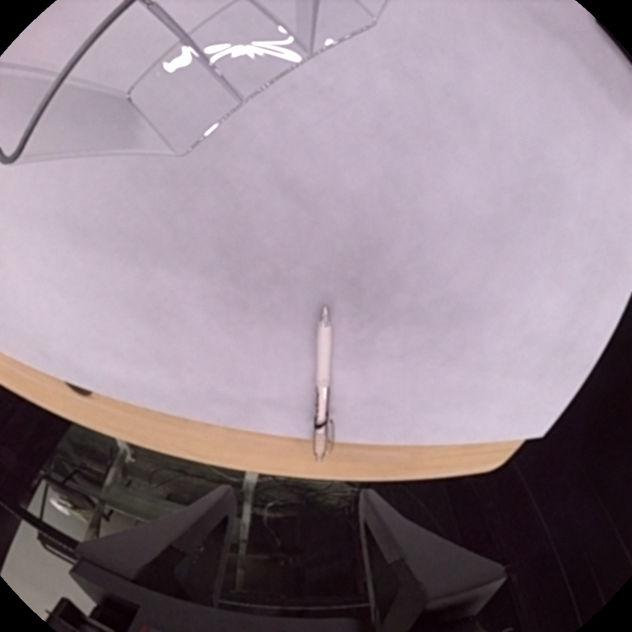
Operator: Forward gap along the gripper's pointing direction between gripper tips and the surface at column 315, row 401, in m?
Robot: Roughly 0.076 meters.
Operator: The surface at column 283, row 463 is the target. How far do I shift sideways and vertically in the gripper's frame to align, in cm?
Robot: Aligning the claw with the surface at column 283, row 463 in gripper coordinates takes 2.5 centimeters to the left and 8.5 centimeters down.
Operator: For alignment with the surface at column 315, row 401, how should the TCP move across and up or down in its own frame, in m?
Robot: The alignment correction needed for the surface at column 315, row 401 in the gripper's own frame is 0.008 meters to the right and 0.018 meters up.
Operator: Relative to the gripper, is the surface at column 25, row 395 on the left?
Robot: Yes.
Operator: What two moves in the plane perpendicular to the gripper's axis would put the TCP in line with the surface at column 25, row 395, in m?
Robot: Move 0.381 meters to the left and 0.035 meters down.
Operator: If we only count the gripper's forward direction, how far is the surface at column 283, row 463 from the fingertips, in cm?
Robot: 14.4 centimeters.
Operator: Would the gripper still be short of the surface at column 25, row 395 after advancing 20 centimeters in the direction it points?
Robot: No.
